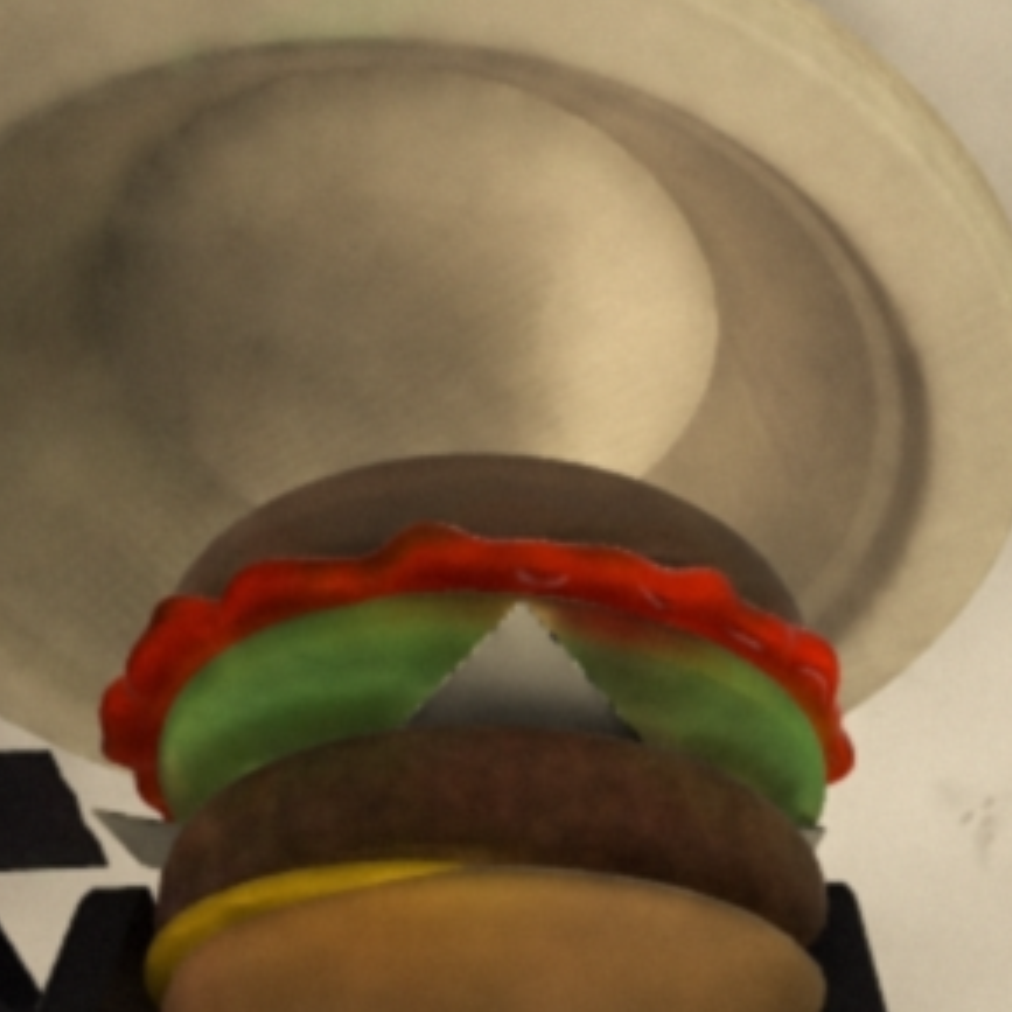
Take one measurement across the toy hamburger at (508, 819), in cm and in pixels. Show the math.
Actual span ≈ 7.6 cm
Opposite edges: (98, 819), (818, 819)
Span in pixels = 818 - 98 = 720 px
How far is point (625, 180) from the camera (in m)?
0.183
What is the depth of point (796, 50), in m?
0.132
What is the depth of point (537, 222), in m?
0.188
